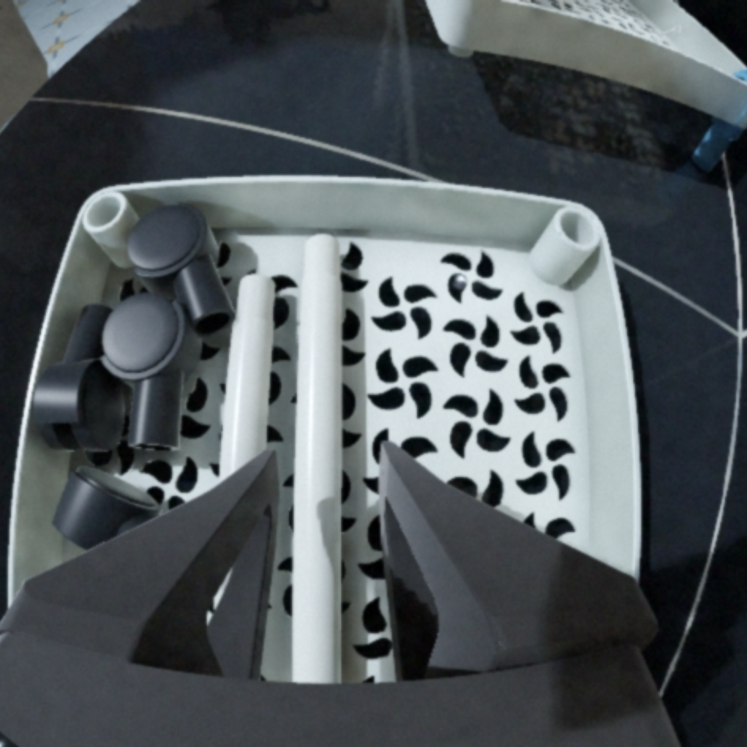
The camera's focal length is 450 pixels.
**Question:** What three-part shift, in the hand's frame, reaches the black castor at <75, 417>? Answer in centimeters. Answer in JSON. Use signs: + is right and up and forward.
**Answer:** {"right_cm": -7.8, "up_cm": 0.6, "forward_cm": 1.2}

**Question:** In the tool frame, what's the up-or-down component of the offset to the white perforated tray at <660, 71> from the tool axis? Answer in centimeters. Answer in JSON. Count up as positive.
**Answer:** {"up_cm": 14.2}

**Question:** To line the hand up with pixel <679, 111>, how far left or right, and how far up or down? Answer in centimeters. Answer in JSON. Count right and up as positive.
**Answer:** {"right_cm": 24.9, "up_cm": 14.6}

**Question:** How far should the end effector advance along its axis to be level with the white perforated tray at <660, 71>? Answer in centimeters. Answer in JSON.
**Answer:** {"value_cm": 10.6}

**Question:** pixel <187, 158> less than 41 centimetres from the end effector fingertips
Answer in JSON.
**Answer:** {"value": true}

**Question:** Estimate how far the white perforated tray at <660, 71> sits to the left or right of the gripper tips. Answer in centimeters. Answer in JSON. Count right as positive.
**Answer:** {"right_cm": 16.2}

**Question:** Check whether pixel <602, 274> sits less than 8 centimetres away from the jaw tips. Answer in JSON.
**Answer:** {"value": false}

